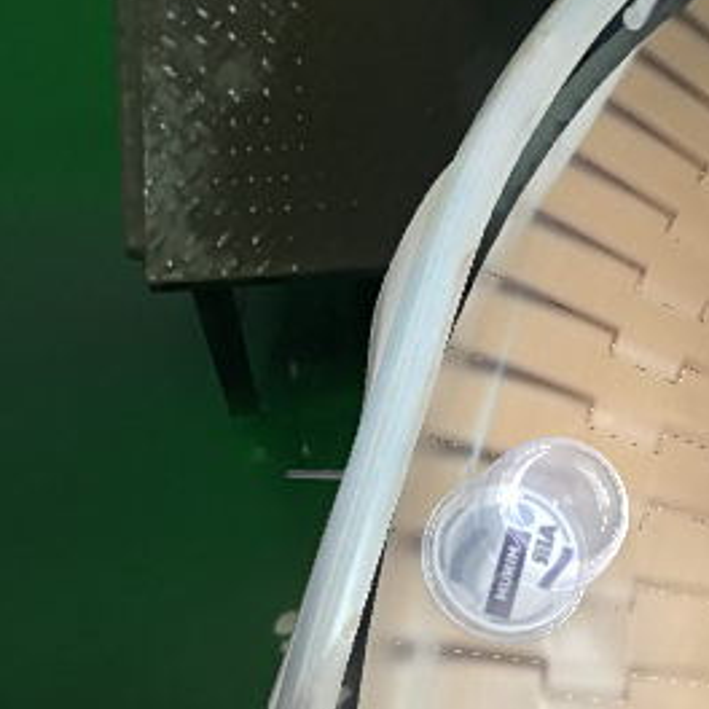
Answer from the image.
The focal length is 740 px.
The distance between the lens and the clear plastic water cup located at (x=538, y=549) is 20.4 centimetres.
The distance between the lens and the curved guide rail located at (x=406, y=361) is 25.4 centimetres.
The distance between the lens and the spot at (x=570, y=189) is 36.4 centimetres.
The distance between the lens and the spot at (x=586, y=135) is 38.0 centimetres.
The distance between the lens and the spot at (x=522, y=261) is 34.4 centimetres.
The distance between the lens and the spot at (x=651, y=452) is 30.1 centimetres.
